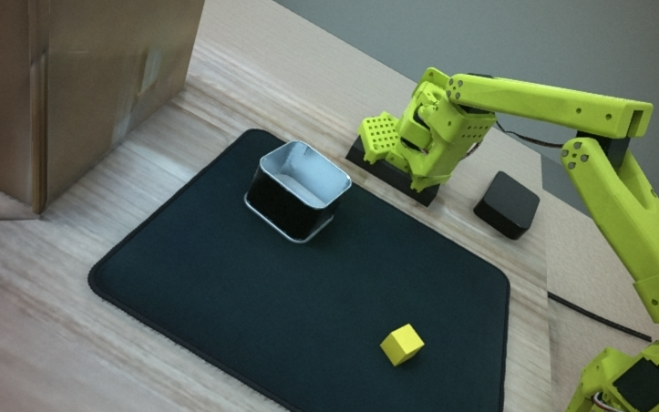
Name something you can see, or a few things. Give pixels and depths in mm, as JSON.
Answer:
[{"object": "yellow cube", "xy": [401, 349], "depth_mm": 338}, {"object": "black tin", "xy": [297, 211], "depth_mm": 373}]

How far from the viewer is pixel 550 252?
0.633m

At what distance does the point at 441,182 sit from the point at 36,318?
15.02 inches

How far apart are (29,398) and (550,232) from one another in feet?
2.034

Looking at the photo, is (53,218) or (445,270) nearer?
(53,218)

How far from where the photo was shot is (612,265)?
674mm

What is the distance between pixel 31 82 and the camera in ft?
0.837

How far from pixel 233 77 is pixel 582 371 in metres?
0.434

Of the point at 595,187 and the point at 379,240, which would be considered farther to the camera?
the point at 379,240

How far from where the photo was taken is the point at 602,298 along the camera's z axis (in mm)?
605

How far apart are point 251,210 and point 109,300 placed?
0.432 feet

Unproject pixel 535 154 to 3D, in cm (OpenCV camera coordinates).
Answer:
(30.2, -7.6, 71.9)

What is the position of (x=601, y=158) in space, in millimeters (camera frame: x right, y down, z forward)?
(181, -32, 327)

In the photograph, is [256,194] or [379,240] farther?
[379,240]

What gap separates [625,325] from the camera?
584mm

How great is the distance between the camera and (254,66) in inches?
22.41

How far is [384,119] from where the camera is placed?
547mm

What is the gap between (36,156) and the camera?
0.943 ft
